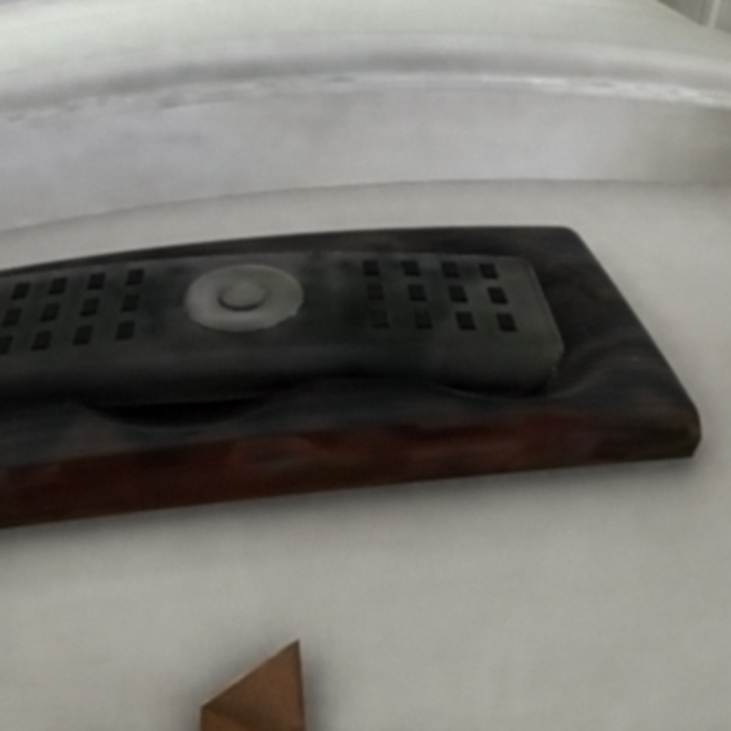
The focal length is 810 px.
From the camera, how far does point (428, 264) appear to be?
25.7cm

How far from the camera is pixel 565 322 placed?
10.92 inches

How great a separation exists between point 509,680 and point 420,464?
65 millimetres

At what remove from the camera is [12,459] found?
20.2 centimetres

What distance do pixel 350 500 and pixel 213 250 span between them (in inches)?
4.32

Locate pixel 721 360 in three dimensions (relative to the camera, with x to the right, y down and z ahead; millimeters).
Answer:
(132, -7, 286)

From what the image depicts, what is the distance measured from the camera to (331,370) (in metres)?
0.230

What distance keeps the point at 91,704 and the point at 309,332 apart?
11.5 centimetres

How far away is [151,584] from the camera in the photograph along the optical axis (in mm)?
194

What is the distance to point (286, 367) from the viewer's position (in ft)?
0.746

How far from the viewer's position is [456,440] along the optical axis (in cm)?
22.1

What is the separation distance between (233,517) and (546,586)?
0.085 m

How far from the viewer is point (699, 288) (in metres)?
0.321

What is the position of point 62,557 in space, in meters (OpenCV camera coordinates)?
(-0.080, 0.049, 0.199)
